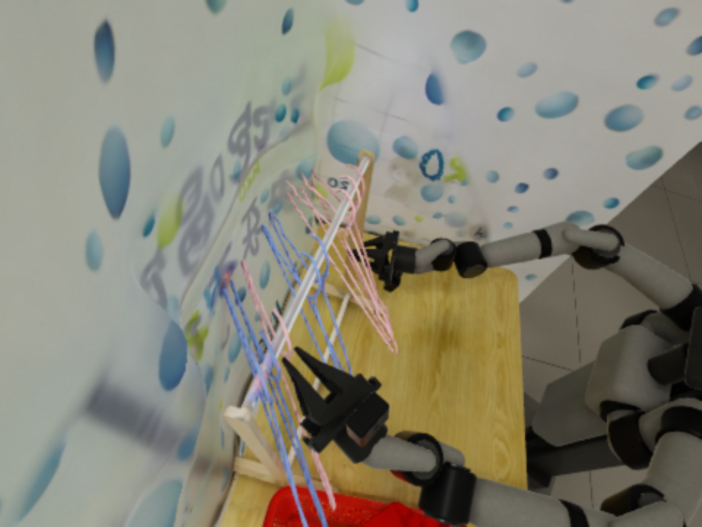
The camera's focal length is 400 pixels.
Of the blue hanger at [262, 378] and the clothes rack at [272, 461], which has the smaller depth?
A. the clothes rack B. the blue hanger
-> B
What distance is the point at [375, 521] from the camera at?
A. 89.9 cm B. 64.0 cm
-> B
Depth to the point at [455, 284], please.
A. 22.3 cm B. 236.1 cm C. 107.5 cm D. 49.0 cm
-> C
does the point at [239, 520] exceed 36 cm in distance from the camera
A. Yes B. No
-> A
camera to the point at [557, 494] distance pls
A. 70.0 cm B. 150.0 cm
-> B
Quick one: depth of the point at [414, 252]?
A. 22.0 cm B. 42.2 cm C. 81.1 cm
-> C
